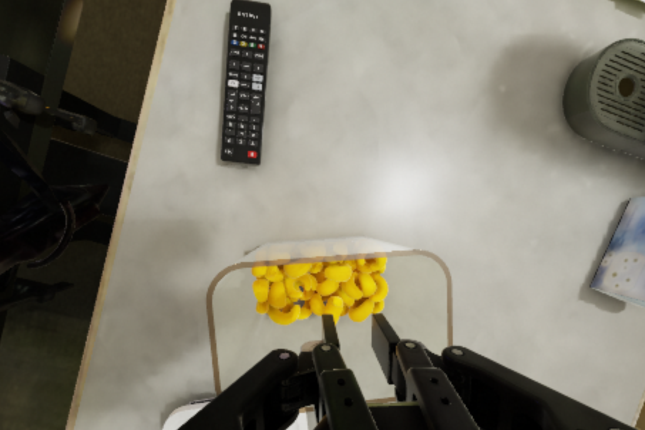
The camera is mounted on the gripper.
Measured from the camera, the black remote control @ (252, 44) is 0.265m away.
Tip to tip, the black remote control @ (252, 44) measures about 0.167m.
A gripper closing on the black remote control @ (252, 44) needs an opening of about 0.042m.
